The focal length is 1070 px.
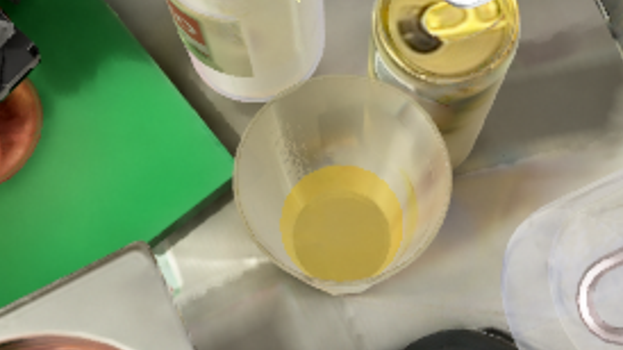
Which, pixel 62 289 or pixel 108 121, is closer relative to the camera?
pixel 62 289

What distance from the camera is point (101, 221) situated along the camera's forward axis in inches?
21.19

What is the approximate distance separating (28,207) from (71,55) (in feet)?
0.275

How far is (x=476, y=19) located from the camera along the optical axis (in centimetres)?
41.1

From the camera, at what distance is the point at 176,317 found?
45.0 centimetres

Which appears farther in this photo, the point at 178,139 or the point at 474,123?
the point at 178,139

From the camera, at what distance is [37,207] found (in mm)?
541

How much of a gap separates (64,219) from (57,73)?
0.078 meters

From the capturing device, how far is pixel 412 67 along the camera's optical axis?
0.411 metres

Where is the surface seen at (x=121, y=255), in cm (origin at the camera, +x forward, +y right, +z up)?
(45.7, -8.1, -3.4)

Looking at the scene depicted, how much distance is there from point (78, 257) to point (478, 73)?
23.5cm

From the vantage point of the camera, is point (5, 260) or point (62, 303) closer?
point (62, 303)

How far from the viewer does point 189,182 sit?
0.542 metres

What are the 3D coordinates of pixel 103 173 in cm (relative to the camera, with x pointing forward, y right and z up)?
(54.4, -10.6, 0.1)

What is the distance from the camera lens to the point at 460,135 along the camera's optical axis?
47.8 cm

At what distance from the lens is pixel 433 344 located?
20.39 inches
